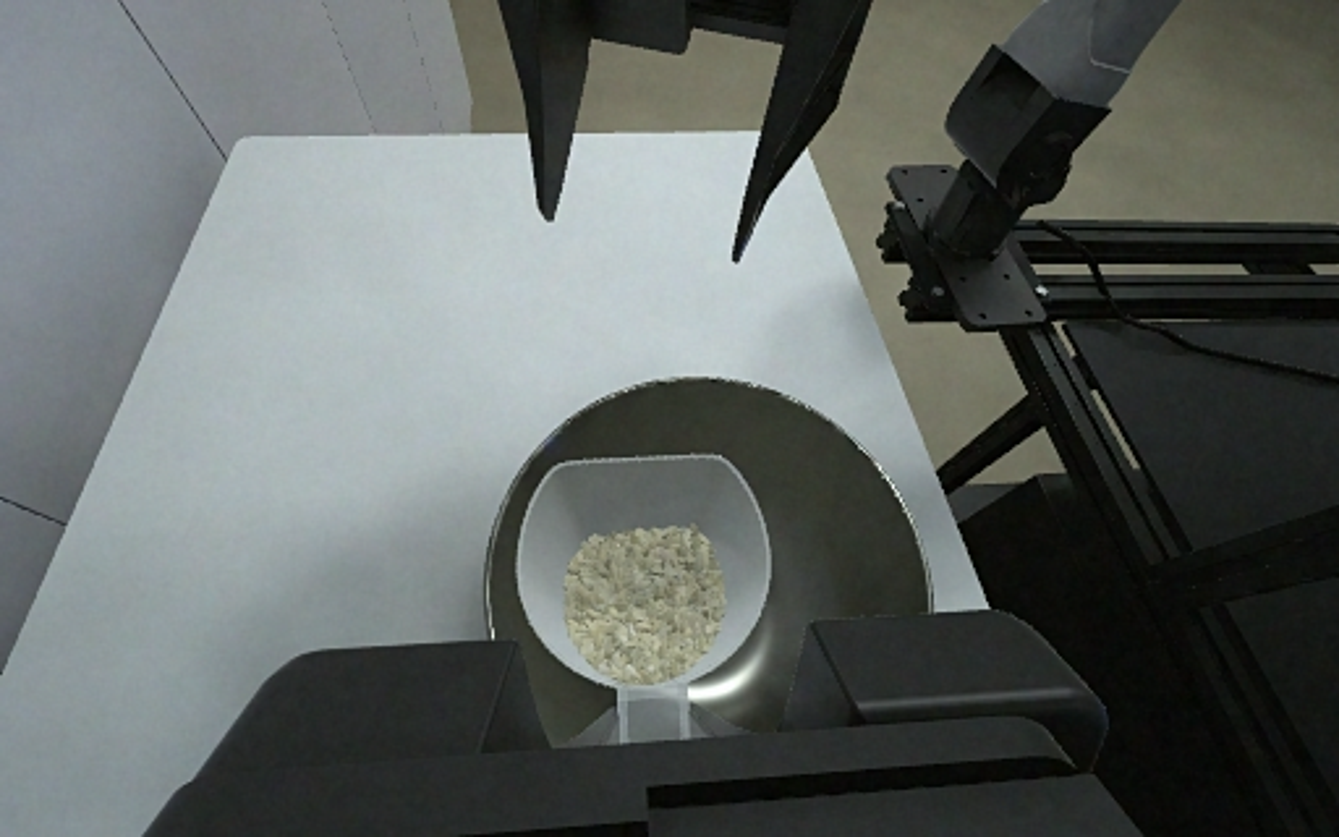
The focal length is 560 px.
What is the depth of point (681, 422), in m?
0.352
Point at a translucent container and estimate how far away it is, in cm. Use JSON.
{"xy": [665, 553], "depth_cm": 20.3}
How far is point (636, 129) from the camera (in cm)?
185.5
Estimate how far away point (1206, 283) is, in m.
0.521
